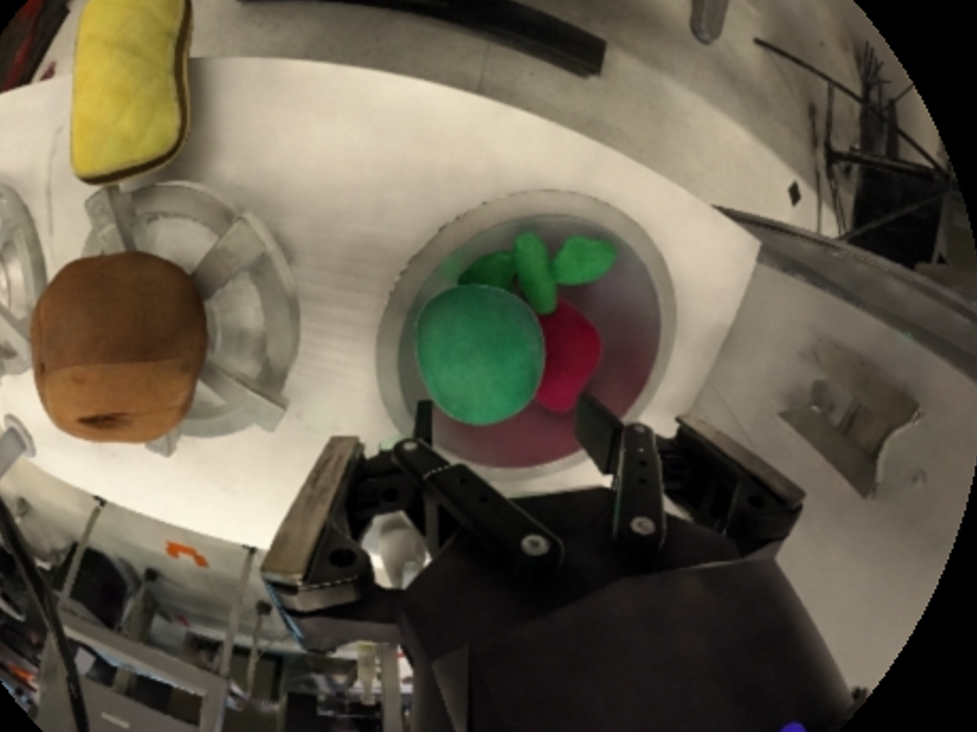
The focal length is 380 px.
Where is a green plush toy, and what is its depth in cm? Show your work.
Pixel: (465, 364)
Endpoints: (479, 285), (479, 425)
Size in the image = 425 - 285 = 140 px
Physical size ≈ 6.3 cm
Distance = focal length · physical size / size in the image = 380 · 6.3 / 140 = 17.1 cm
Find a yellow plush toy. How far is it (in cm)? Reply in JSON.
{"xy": [130, 67], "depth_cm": 6.7}
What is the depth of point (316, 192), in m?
0.14
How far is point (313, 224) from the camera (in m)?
0.14
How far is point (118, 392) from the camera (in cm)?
8.7
